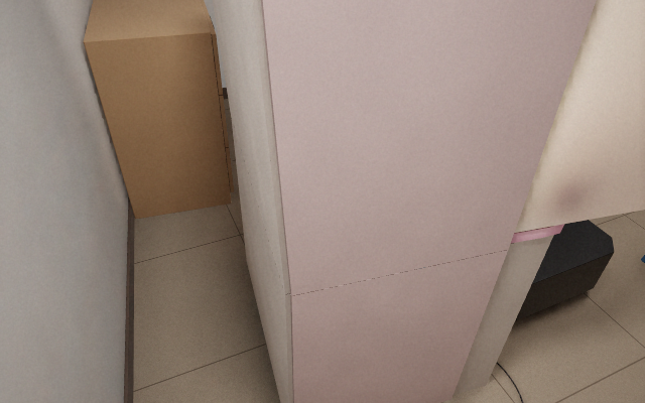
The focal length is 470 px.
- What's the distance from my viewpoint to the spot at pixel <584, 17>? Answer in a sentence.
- It's about 791mm away.
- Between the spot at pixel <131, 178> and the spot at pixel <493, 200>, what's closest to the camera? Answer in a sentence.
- The spot at pixel <493, 200> is nearer.
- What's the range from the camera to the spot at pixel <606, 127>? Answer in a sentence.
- The depth is 979mm.
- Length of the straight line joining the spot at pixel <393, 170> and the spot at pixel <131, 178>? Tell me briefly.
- Just about 1572mm.
